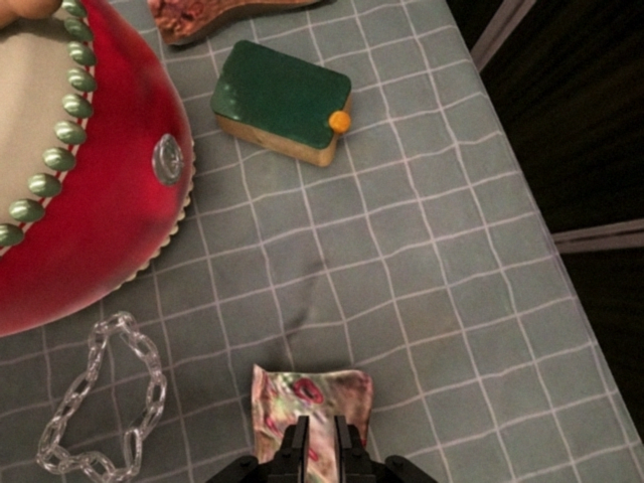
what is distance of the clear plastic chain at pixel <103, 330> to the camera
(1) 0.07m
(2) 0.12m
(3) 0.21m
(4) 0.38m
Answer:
3
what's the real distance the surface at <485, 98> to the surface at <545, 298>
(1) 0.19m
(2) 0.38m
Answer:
1
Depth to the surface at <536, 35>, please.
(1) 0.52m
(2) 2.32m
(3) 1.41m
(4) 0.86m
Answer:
1
